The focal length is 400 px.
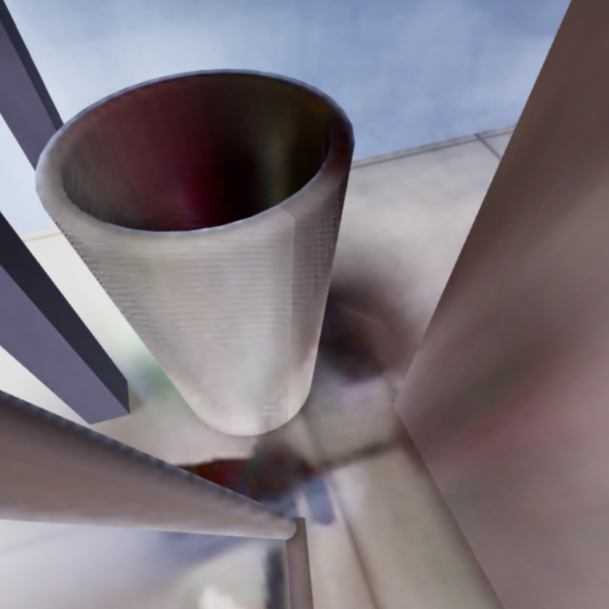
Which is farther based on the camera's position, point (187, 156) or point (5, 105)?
point (5, 105)

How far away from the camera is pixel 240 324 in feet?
0.711

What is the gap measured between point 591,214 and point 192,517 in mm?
172

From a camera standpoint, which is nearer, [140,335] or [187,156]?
[140,335]

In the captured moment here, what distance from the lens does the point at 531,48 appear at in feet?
2.002

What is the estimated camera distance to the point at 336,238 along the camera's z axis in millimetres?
239

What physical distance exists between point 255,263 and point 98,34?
15.83 inches

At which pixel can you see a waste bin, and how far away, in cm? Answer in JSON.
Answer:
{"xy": [165, 193], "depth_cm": 30.3}

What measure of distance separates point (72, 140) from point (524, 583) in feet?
1.264

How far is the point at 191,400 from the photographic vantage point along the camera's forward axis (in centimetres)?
32.5

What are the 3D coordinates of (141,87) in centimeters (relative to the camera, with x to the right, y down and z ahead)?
(-10.3, -13.4, 25.8)

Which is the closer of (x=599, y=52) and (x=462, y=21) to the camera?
(x=599, y=52)

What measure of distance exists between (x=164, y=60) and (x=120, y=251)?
1.288ft

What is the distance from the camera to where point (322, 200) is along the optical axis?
186 millimetres

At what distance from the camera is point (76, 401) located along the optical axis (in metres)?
0.338

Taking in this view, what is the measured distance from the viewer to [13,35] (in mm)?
353

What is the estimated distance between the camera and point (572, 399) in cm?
18.8

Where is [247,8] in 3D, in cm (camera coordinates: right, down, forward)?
(-6.4, -31.2, 45.9)
